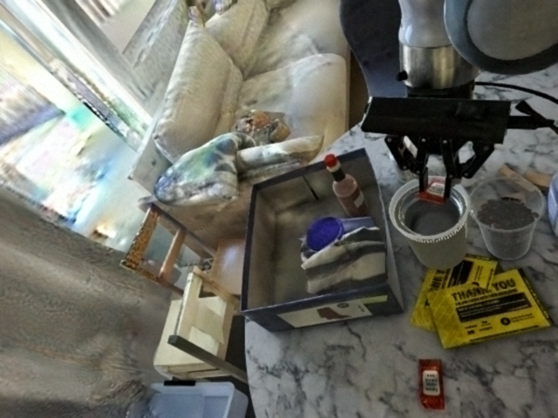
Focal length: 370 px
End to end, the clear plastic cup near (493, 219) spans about 13.2 centimeters.
